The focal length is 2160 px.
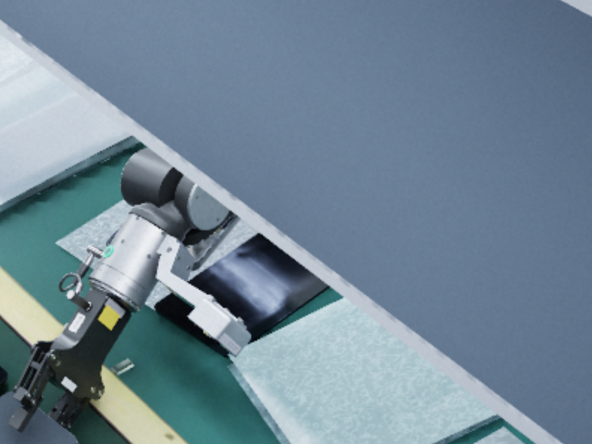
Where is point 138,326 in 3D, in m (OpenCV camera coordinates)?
(-0.155, 0.103, 2.121)

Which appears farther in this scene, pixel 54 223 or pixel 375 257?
pixel 54 223

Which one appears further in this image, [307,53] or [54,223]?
[54,223]

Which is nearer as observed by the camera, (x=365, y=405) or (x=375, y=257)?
(x=375, y=257)

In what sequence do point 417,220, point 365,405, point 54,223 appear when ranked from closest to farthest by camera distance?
point 417,220, point 365,405, point 54,223

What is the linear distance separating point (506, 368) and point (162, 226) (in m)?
0.878

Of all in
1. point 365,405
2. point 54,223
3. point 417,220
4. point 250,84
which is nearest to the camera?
point 417,220

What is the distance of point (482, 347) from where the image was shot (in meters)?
1.176

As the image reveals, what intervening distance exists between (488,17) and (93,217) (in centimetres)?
127.0

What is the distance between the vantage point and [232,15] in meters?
1.284

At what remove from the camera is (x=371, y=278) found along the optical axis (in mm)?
1255

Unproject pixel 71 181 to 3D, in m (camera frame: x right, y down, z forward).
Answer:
(-0.245, -0.044, 2.345)

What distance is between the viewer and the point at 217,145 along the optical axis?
4.483ft

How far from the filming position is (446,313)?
1196 millimetres

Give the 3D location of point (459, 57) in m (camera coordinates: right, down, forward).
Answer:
(0.082, -0.083, 1.090)

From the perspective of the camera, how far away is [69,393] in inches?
79.51

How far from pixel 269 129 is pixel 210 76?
6.7 cm

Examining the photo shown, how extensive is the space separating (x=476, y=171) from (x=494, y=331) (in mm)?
96

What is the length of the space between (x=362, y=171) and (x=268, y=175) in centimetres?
11.6

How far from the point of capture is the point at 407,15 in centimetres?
111.7

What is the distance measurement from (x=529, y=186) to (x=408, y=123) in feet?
0.333

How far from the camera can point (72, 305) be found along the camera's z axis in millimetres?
2167

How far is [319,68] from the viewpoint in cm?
121.7
